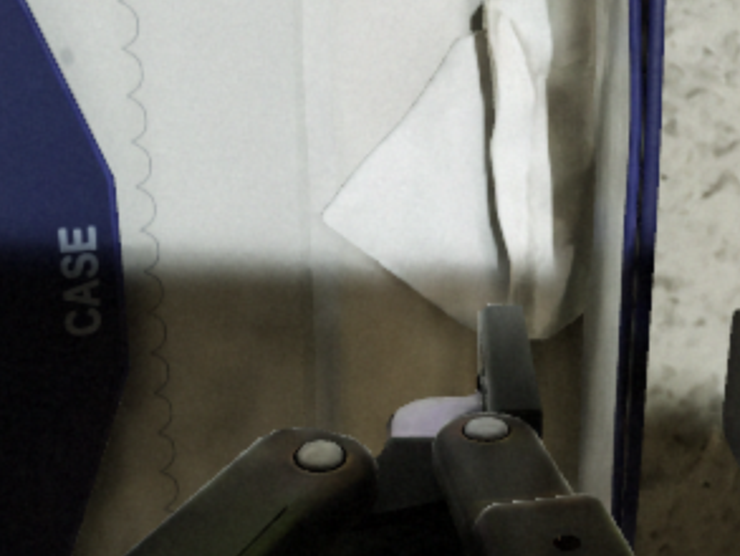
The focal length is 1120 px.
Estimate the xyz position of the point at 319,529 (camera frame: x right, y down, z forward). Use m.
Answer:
(-0.005, 0.025, 0.115)

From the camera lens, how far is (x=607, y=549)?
0.10m

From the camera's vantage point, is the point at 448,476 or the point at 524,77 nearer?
the point at 448,476

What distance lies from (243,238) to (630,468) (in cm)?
8.1

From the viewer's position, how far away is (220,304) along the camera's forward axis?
213 millimetres

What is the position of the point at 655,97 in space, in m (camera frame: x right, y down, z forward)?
(0.042, -0.026, 0.158)

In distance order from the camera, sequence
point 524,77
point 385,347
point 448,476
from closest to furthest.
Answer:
1. point 448,476
2. point 524,77
3. point 385,347

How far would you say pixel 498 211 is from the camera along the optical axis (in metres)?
0.20

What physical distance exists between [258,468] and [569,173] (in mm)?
106

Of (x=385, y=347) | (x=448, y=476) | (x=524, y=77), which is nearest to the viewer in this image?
(x=448, y=476)

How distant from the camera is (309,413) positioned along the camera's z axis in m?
0.23

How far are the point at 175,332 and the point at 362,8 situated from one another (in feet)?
0.23

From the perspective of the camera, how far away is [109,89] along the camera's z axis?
0.20 meters

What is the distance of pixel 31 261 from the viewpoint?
198 mm

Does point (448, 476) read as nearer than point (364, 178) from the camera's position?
Yes

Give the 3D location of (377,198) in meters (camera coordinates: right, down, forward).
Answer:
(0.002, -0.015, 0.206)

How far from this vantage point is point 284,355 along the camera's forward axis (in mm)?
219

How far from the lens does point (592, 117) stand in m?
0.21

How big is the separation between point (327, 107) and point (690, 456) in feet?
0.40

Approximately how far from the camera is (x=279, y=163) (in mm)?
206

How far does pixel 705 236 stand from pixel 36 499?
0.466 feet

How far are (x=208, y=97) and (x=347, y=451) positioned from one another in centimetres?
9.4
